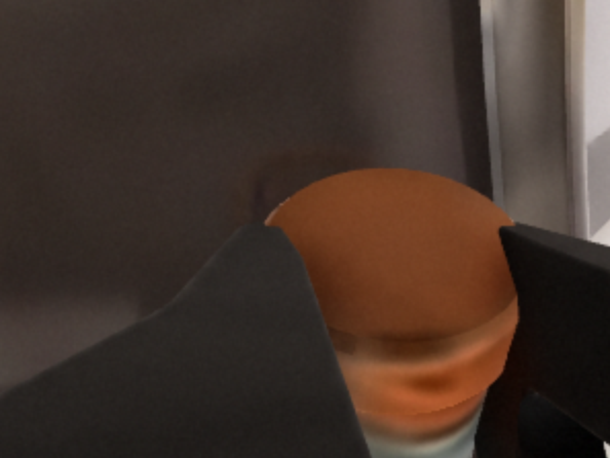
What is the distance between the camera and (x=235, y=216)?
0.445 ft

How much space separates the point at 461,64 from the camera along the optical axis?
13.3 centimetres

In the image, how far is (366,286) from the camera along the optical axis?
0.261 ft

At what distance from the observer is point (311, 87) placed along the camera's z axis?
0.129 m

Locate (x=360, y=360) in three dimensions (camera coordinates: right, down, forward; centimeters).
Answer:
(0.4, 0.9, 7.6)

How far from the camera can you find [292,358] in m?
0.043

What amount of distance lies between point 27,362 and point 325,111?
48 mm

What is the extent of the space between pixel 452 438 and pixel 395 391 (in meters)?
0.011

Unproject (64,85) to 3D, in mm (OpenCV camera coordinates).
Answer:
(-26, -16, 122)

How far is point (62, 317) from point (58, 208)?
0.015 meters

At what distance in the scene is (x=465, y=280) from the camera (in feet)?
0.265

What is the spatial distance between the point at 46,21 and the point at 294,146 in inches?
1.27

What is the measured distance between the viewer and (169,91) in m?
0.126

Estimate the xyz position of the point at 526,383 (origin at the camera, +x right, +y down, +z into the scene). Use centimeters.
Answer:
(1.5, 1.0, 7.8)

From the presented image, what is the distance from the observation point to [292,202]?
8.6cm

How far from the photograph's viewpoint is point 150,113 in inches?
4.98
